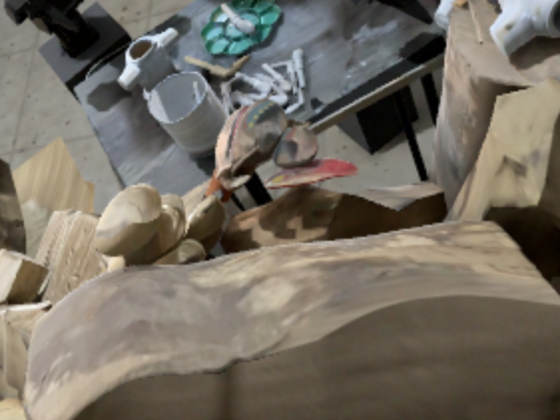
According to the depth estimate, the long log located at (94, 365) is 63 centimeters from the camera.
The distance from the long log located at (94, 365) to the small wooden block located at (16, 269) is 45 centimeters.
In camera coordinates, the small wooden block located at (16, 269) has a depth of 102 centimeters.
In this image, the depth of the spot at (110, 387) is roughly 62 centimeters.
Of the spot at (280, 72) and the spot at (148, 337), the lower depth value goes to the spot at (148, 337).
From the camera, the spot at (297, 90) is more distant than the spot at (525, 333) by 38 centimeters.
